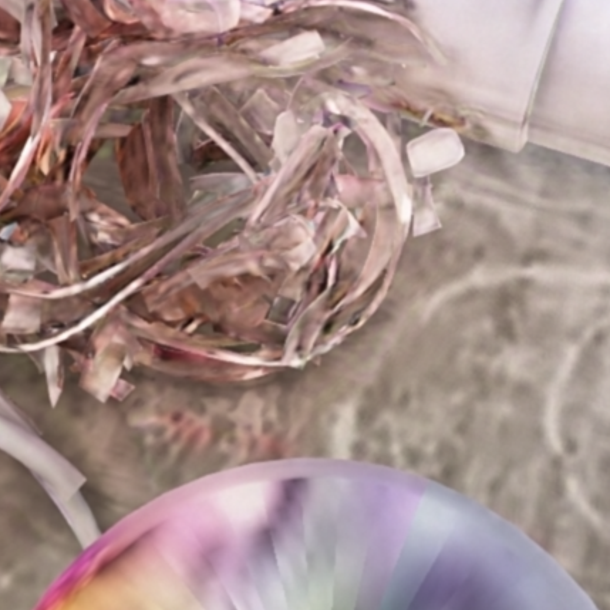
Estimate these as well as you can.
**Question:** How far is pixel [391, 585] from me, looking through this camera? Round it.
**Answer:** 0.08 metres

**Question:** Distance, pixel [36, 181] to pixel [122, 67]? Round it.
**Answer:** 0.05 metres

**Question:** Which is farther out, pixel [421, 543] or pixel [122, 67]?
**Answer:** pixel [122, 67]

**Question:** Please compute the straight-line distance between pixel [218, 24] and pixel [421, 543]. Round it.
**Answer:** 0.23 metres

